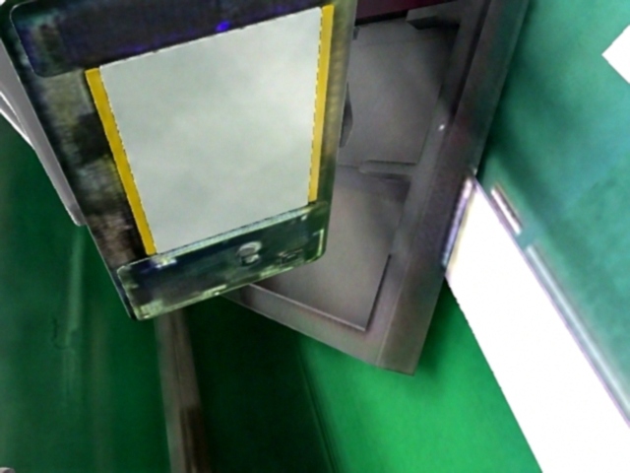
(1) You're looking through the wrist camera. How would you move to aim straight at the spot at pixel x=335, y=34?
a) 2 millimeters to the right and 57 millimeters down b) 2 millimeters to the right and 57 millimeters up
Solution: b
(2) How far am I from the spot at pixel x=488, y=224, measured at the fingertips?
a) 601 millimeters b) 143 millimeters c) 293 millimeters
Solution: c
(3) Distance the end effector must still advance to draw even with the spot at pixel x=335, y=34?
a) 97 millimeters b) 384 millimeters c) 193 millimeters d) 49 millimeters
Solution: a
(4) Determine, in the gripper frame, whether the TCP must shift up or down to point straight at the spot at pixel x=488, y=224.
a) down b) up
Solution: a
